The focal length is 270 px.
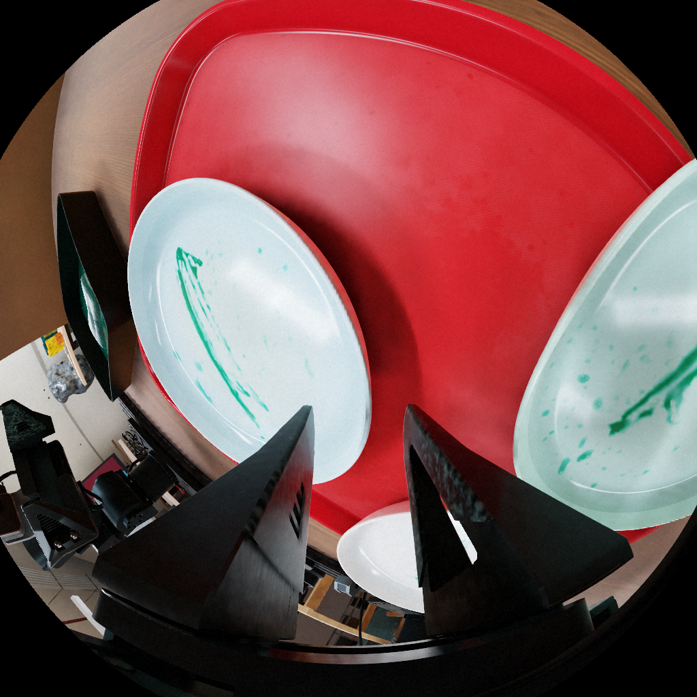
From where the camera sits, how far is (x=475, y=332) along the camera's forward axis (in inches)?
3.72

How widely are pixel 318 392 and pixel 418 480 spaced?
6.9 cm

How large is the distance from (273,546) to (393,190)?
0.348 feet

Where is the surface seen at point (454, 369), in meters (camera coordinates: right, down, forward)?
(0.043, 0.009, 0.105)

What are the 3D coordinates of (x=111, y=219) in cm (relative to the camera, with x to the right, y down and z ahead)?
(-22.8, -12.4, 17.1)

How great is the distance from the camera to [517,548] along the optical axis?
0.027 m

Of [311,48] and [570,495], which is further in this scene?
[570,495]

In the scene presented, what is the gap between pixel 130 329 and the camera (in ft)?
0.650

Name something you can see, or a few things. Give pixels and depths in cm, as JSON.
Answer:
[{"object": "pale blue dirty plate", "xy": [220, 304], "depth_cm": 13.6}]

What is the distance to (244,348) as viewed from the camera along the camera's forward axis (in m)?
0.144

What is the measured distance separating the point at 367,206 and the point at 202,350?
13.9 cm

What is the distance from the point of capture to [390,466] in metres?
0.150

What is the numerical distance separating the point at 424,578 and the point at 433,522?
0.065 ft

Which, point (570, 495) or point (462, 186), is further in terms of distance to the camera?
point (570, 495)

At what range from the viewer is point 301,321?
118 millimetres

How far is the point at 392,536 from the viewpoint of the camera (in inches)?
6.58

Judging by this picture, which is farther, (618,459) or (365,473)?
(365,473)

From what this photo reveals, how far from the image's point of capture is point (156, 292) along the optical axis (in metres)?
0.159
